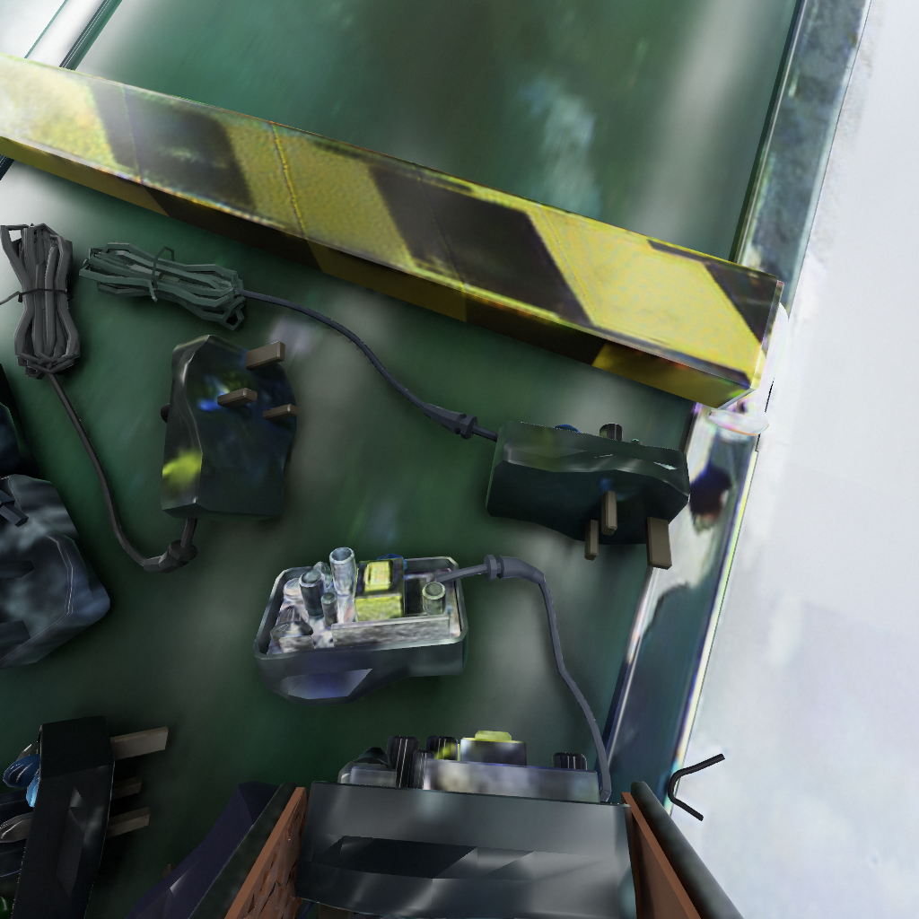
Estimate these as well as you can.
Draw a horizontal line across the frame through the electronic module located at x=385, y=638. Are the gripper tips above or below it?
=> Below.
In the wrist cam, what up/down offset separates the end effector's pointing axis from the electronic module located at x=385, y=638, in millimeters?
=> Up: 33 mm.
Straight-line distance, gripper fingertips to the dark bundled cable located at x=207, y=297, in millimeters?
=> 241 mm.
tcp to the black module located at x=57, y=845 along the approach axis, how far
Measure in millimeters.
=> 39 mm.
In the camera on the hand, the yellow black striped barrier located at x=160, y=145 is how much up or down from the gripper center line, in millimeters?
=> Up: 255 mm.
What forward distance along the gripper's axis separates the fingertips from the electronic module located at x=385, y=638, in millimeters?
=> 46 mm.
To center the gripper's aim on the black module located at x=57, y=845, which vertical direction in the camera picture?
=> Down.
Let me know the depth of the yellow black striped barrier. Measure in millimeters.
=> 226 mm.
